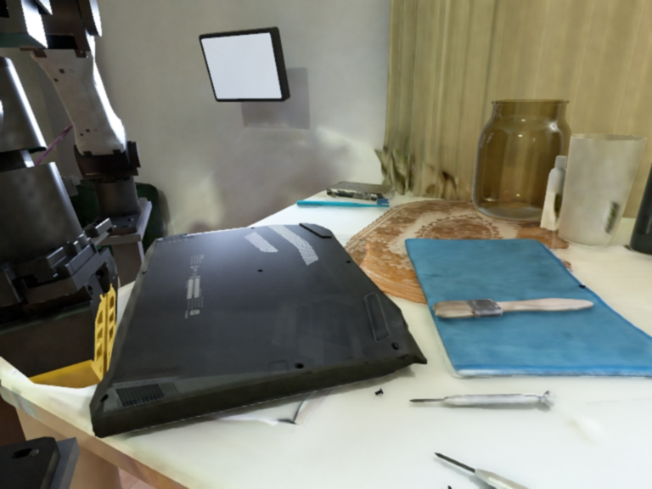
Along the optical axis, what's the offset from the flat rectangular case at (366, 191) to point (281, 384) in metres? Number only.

-0.538

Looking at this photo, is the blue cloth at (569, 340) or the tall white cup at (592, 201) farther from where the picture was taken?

tall white cup

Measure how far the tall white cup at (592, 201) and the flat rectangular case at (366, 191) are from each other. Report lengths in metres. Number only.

0.400

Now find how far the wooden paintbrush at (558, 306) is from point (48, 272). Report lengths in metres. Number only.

0.425

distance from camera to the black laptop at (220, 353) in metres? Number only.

0.319

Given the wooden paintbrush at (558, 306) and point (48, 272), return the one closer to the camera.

point (48, 272)

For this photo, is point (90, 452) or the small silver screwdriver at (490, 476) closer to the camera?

small silver screwdriver at (490, 476)

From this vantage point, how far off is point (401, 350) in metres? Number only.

0.325

